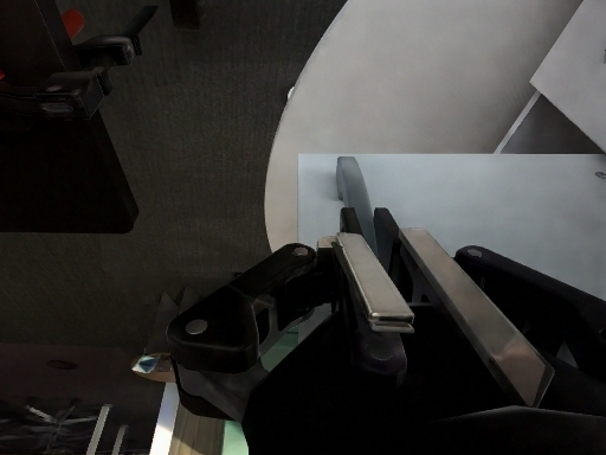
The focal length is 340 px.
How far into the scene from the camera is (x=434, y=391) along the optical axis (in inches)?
2.88

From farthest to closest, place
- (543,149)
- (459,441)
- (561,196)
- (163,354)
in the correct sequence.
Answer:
1. (163,354)
2. (543,149)
3. (561,196)
4. (459,441)

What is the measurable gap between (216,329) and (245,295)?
0.049ft

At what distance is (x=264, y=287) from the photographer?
103 mm

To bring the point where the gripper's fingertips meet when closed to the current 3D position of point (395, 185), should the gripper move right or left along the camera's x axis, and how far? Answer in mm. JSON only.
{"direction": "right", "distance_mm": 34}

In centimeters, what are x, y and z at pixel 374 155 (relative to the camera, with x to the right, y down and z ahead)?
(5.4, -5.4, 25.9)

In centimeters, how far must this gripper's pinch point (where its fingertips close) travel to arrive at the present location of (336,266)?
6.2

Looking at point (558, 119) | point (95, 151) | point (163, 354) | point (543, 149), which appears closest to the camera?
point (95, 151)

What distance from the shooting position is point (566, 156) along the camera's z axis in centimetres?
26.2

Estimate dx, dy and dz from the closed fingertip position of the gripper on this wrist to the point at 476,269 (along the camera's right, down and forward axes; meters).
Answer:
(0.029, 0.016, -0.056)

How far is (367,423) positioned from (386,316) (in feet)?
0.068

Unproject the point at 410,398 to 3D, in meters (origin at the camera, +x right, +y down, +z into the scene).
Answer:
(0.022, 0.036, 0.072)

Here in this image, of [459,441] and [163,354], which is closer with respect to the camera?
[459,441]

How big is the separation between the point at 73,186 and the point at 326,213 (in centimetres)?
29.1

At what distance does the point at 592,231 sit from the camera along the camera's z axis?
208 mm

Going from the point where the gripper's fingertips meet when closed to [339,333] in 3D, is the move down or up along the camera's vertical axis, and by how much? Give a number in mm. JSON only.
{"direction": "down", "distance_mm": 29}

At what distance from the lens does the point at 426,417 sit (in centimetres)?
6.8

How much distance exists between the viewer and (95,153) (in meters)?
0.327

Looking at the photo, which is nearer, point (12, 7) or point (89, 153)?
point (12, 7)

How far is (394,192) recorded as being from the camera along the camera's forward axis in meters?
0.231

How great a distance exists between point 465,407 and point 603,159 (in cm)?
28.6

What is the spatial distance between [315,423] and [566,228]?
0.218 meters

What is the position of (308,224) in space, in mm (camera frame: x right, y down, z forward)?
(3, -2, 209)

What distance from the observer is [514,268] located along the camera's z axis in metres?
0.113

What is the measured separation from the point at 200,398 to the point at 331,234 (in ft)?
0.424

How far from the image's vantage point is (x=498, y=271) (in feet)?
0.369

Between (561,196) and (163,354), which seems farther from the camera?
(163,354)
